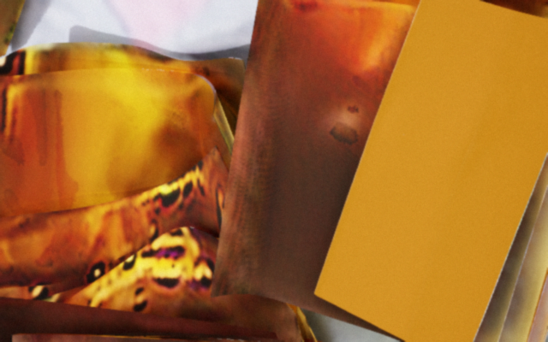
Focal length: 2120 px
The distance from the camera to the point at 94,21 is 31.6 in.
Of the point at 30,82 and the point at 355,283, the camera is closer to the point at 355,283.
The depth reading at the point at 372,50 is 25.9 in.
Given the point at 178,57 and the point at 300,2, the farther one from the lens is the point at 178,57.
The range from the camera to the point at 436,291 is 24.8 in.
